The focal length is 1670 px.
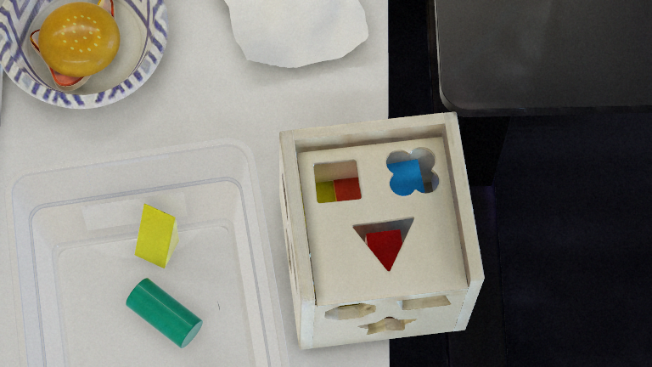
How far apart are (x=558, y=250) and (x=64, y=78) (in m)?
0.95

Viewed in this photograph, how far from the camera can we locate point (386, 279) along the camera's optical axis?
1.28 metres

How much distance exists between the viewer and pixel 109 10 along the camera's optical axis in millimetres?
1484

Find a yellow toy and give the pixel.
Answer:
(154, 239)

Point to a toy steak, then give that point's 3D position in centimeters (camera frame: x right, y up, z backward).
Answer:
(59, 80), at (-23.4, 9.0, -145.9)

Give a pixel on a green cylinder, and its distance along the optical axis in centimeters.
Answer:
(175,315), 136.8 centimeters

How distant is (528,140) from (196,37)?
87.9cm

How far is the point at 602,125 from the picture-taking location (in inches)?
90.07

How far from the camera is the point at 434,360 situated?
2.17m

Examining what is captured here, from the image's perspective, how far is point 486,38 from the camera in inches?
52.50

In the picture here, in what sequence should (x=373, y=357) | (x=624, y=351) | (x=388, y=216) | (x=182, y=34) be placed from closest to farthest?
(x=388, y=216) < (x=373, y=357) < (x=182, y=34) < (x=624, y=351)

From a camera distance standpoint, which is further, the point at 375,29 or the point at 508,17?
the point at 375,29

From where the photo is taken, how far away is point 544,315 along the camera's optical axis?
2.19 metres

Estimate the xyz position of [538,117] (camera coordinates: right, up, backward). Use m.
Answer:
(0.292, 0.090, -2.290)

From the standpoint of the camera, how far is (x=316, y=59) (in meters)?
1.48

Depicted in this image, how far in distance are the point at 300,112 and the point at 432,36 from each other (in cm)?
79.4

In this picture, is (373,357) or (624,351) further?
(624,351)

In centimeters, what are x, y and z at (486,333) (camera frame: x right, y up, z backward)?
(20.1, -18.8, -208.8)

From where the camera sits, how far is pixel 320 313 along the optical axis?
4.258 ft

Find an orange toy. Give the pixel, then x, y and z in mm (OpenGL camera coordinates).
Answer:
(62,42), at (-230, 123, -1453)

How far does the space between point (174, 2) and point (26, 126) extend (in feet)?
0.57

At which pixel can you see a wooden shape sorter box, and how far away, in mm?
(438, 292), 1279 mm
